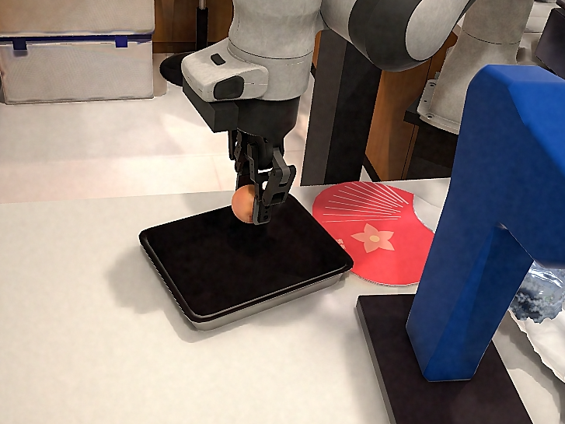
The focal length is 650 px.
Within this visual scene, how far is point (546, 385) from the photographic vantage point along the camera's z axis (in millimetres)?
763

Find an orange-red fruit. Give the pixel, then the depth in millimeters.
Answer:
[247, 194], 773 millimeters

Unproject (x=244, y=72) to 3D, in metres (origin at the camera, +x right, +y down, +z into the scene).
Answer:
(-0.037, -0.135, 0.634)

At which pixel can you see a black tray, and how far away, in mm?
(255,273), 860 mm

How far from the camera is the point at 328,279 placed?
0.840m

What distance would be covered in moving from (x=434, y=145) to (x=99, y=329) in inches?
31.46

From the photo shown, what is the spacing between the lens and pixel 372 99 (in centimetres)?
197.5

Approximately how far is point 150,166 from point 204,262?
1616 millimetres

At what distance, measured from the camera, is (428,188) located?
3.479ft

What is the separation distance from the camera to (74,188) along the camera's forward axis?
7.455ft

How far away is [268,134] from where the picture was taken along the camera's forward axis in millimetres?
692

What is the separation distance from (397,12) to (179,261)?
445 millimetres

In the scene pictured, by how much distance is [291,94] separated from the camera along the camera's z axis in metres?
0.664

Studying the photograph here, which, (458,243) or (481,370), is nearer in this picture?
(458,243)

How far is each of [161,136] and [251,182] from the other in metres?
1.860

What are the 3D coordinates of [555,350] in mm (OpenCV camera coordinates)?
(311, 157, 743)

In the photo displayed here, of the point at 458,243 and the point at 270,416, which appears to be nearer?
the point at 458,243

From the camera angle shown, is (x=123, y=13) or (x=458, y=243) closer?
(x=458, y=243)

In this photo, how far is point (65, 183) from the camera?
2292mm
